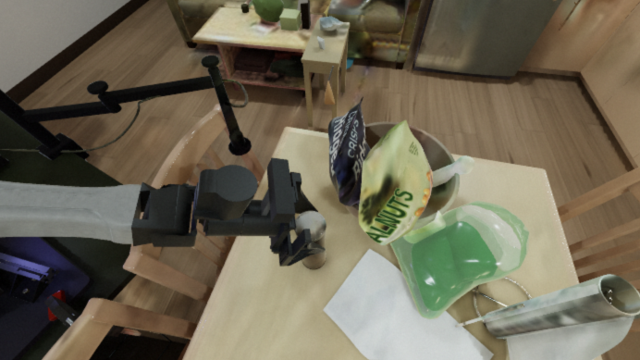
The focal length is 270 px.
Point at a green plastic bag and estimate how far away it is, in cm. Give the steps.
Position in the image: (477, 233)
Endpoints: (407, 282), (517, 216)
Span in the image = √((517 − 407)² + (282 − 216)²) = 128 px
Real span ≈ 23.9 cm
Depth = focal length × real span ÷ span in the image = 270 × 23.9 ÷ 128 = 50.4 cm
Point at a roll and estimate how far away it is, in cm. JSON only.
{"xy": [580, 312], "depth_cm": 33.6}
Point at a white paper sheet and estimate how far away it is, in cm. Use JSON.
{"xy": [370, 305], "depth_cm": 55.2}
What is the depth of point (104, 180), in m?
0.692
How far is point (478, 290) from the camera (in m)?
0.571
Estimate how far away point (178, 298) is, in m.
1.256
